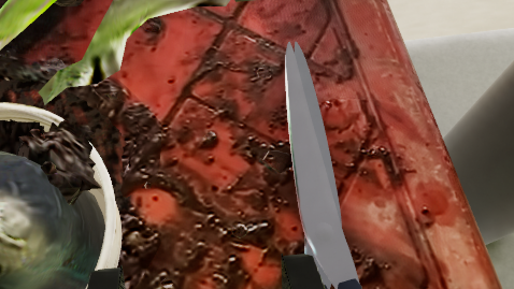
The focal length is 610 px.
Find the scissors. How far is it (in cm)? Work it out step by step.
Pixel: (301, 91)
Opposite edges: (295, 187), (334, 178)
Size in pixels = √((334 - 295)² + (187 - 178)²) = 40 px
Actual size ≈ 1.9 cm
Distance from the camera = focal length × actual size / size in pixels = 610 × 1.9 / 40 = 29.0 cm
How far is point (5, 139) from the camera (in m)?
0.256
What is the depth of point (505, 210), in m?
0.581
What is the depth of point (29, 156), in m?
0.228
